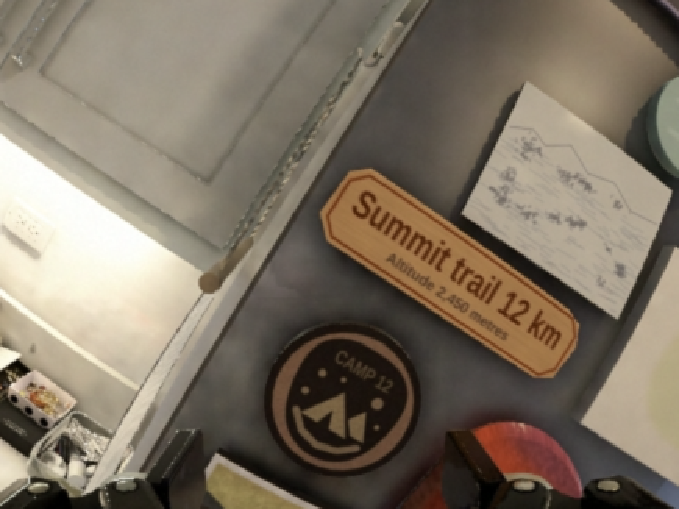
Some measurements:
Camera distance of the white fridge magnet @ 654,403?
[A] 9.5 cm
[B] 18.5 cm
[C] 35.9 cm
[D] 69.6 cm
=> B
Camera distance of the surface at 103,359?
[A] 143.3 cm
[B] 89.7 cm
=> B
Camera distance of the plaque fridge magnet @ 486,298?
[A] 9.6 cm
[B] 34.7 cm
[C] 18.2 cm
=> C
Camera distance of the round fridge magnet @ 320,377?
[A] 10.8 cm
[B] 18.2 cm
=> B
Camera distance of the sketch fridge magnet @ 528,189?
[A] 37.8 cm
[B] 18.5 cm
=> B
